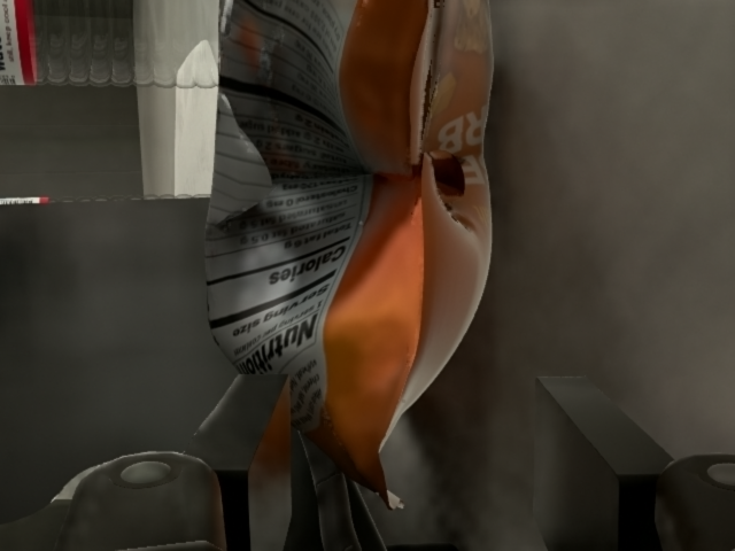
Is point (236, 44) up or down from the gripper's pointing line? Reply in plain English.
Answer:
In the end effector's frame, pointing straight at point (236, 44) requires the gripper to move up.
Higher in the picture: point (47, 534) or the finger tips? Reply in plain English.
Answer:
In the picture, the finger tips appear higher than point (47, 534).
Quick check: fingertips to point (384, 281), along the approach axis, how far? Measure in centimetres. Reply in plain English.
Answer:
The approach-axis offset between the TCP and point (384, 281) is 1.3 cm.
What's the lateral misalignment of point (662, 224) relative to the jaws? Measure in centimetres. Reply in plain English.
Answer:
The lateral move that lines the hand up with point (662, 224) is 3.9 cm to the right.
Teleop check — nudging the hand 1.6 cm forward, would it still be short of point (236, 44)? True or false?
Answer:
true
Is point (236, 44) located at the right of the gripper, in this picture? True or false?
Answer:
false
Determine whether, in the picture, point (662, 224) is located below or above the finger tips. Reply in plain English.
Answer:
Point (662, 224) appears above the finger tips in the picture.
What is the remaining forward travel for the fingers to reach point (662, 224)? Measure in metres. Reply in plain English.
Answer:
The remaining forward travel before the fingers are even with point (662, 224) is 0.011 m.
